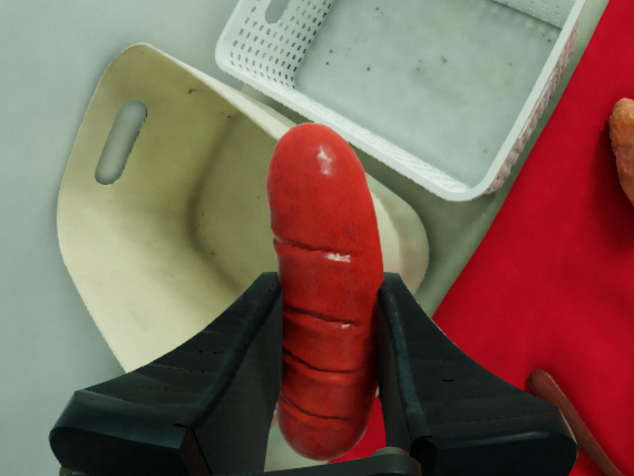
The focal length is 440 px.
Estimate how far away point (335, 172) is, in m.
0.102
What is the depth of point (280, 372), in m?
0.106
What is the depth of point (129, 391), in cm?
5.6
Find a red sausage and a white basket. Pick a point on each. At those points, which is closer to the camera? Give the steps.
Red sausage: at (310, 400), depth ~ 10.2 cm
White basket: at (451, 106), depth ~ 29.4 cm
Depths: 10.2 < 29.4
Answer: red sausage
